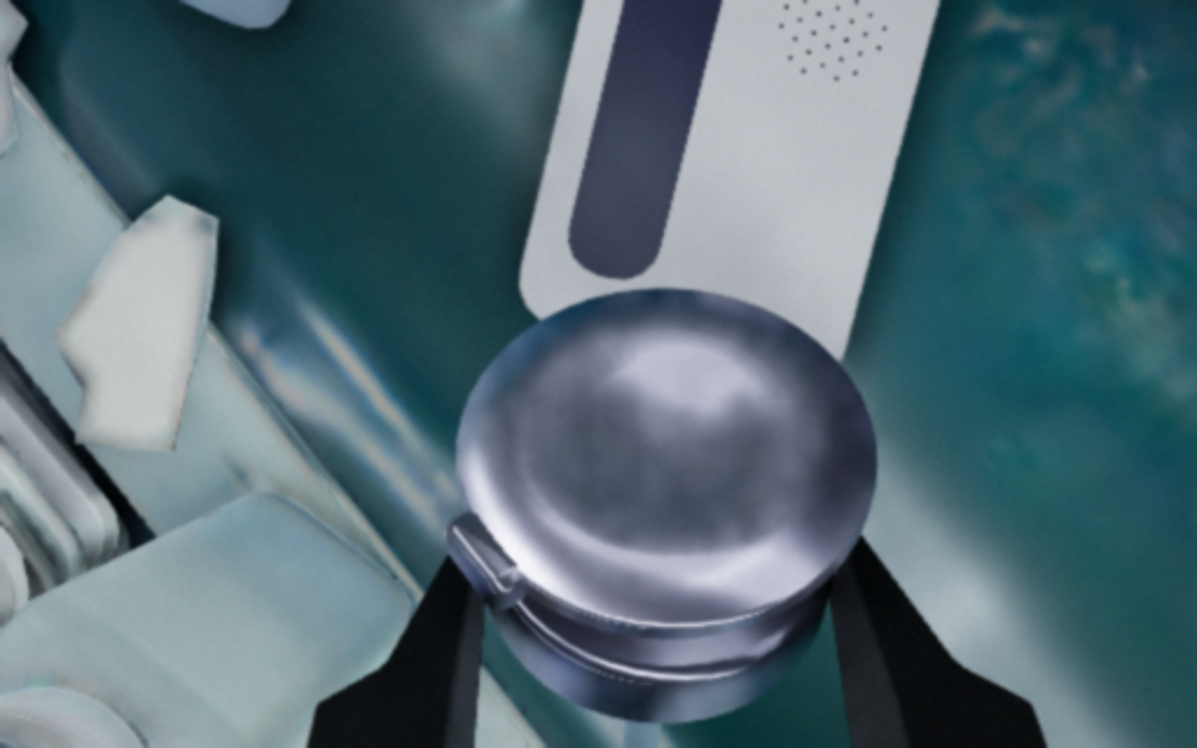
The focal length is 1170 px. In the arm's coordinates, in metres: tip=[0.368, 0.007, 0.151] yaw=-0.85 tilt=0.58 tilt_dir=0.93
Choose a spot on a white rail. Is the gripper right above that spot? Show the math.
White rail: pixel (174, 489)
Going straight down, the gripper lands at: (707, 392)
Gap right in the image ≈ -0.134 m
Gap up in the image ≈ -0.026 m
Image right, in the arm's axes = (cos(yaw), sin(yaw)) = (cos(-0.85), sin(-0.85)) = (0.660, -0.751)
Image up, in the arm's axes = (-sin(yaw), cos(yaw)) = (0.751, 0.660)
Move = gap right × image right + gap up × image up = -0.134 × (0.660, -0.751) + (-0.026) × (0.751, 0.660) = (-0.108, 0.083) m
Target = tip + move = (0.368, 0.007) + (-0.108, 0.083) = (0.260, 0.090) m
Distance to move = √((-0.108)² + 0.083²) = 0.136 m
Lined up (within 0.02 m)? 0.136 ≥ 0.02, so no
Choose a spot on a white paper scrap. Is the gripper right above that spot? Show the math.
White paper scrap: pixel (164, 279)
Going straight down, the gripper lands at: (707, 392)
Gap right in the image ≈ -0.134 m
Gap up in the image ≈ 0.027 m
Image right, in the arm's axes = (cos(yaw), sin(yaw)) = (cos(-0.85), sin(-0.85)) = (0.660, -0.751)
Image up, in the arm's axes = (-sin(yaw), cos(yaw)) = (0.751, 0.660)
Move = gap right × image right + gap up × image up = -0.134 × (0.660, -0.751) + 0.027 × (0.751, 0.660) = (-0.068, 0.118) m
Target = tip + move = (0.368, 0.007) + (-0.068, 0.118) = (0.300, 0.125) m
Distance to move = √((-0.068)² + 0.118²) = 0.136 m
Lined up (within 0.02 m)? 0.136 ≥ 0.02, so no
